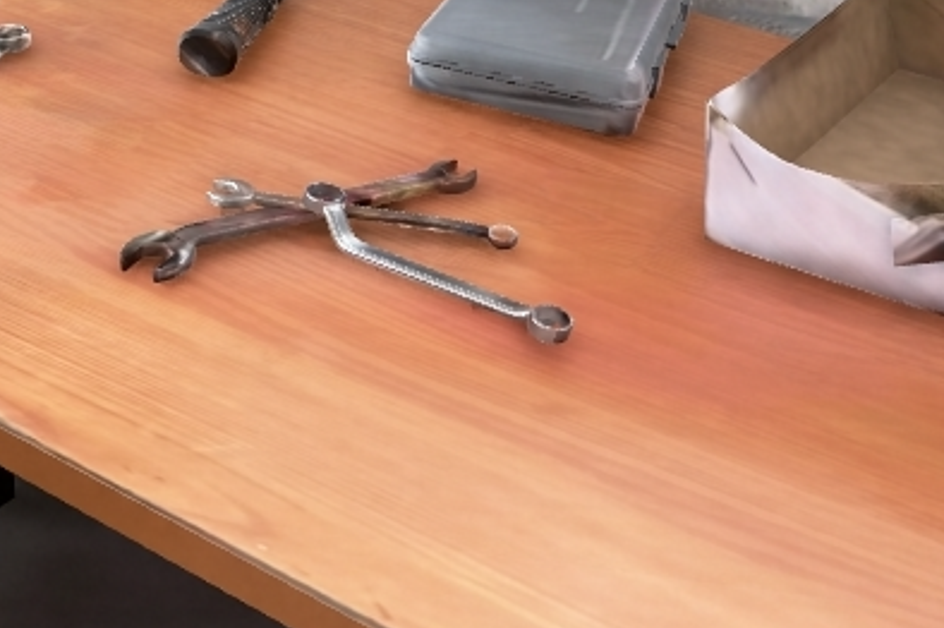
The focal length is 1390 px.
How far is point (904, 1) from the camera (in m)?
0.820
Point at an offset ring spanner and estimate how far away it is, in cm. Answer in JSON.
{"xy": [537, 315], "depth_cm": 55.0}
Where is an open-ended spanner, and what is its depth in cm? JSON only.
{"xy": [161, 240], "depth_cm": 58.5}
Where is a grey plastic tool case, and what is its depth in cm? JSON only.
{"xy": [604, 65], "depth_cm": 72.6}
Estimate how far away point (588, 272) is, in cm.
60.9
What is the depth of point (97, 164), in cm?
65.9
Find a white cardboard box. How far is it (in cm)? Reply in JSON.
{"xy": [858, 185], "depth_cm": 58.7}
